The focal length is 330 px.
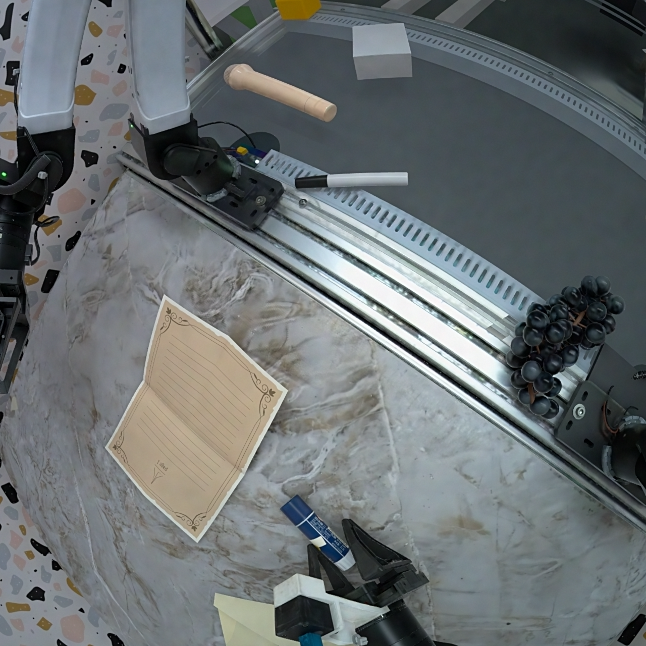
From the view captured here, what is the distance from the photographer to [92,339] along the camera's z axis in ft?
1.435

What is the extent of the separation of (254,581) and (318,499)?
0.149 m

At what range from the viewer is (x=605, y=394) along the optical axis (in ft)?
0.851

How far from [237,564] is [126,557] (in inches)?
8.07

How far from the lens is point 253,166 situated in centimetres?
43.8

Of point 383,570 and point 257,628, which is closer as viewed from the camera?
point 383,570

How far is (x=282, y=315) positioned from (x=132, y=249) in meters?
0.282

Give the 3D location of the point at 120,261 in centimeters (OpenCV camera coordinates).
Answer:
(-31.7, -9.7, 45.2)

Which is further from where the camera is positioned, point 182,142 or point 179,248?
point 179,248

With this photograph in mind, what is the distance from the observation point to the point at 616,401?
262 mm

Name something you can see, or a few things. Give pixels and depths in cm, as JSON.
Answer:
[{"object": "letter", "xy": [171, 442], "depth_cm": 36.4}, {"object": "dark blue glue stick cap", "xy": [298, 515], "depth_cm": 30.0}]

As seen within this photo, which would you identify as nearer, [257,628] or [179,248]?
[257,628]

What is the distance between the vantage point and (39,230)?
0.468 meters

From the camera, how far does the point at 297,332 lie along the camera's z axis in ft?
1.196

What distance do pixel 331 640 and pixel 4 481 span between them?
80.2 cm

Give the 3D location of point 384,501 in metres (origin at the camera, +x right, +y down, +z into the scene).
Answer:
(0.063, 0.185, 0.308)

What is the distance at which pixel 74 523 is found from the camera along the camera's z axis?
0.388 meters

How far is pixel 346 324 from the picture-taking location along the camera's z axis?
0.354 m
